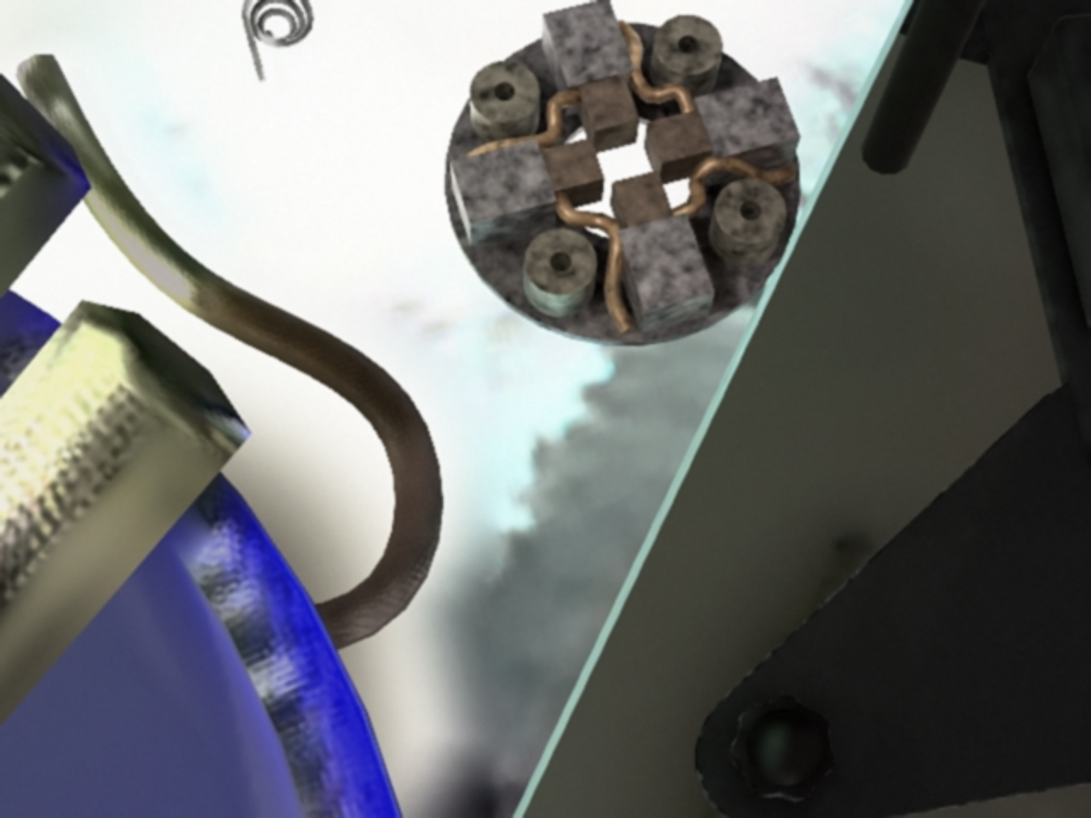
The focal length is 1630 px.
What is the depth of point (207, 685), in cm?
20.8
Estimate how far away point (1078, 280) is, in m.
1.167
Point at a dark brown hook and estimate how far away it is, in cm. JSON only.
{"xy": [404, 423], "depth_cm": 26.0}
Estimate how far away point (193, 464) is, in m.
0.156
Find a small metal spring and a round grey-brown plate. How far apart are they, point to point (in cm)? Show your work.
Small metal spring: pixel (258, 24), depth ≈ 29.1 cm
Round grey-brown plate: pixel (571, 84), depth ≈ 27.8 cm
Gap across the image ≈ 5.7 cm
Depth gap = 29.1 - 27.8 = 1.3 cm
Total distance = sqrt(gap across the image^2 + depth gap^2) = sqrt(5.7^2 + 1.3^2) = 5.8 cm
